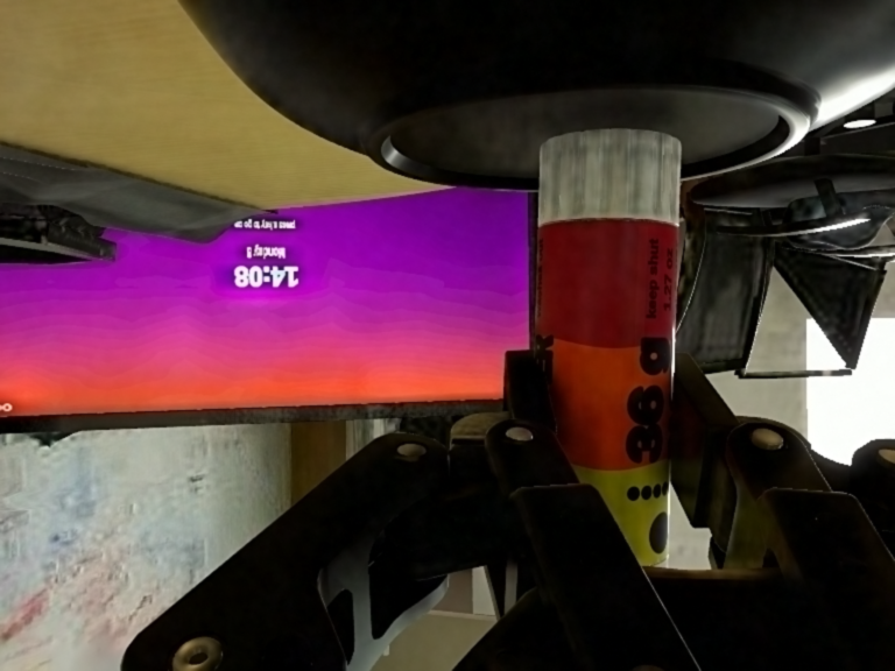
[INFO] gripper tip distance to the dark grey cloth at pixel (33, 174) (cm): 38.9
